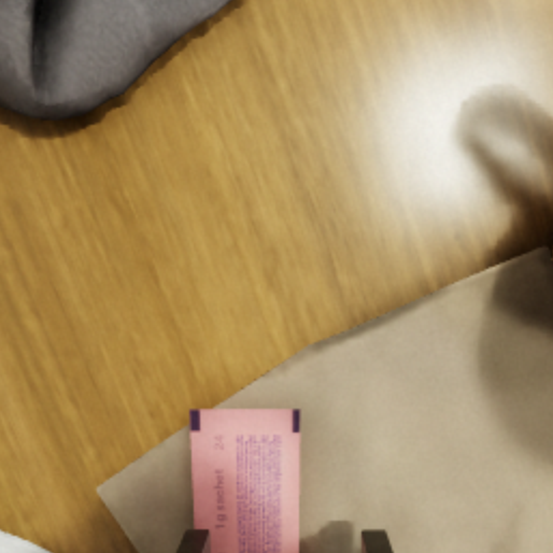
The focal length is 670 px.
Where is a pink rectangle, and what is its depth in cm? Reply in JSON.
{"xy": [242, 461], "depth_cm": 21.2}
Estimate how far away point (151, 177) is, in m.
0.20
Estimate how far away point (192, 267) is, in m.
0.21
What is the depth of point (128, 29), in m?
0.18
